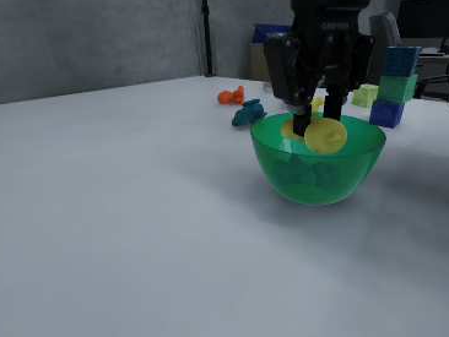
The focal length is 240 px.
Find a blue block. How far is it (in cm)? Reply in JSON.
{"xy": [389, 114], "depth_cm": 52.3}
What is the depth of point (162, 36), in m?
1.12
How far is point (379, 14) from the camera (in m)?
1.64
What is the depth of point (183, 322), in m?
0.17
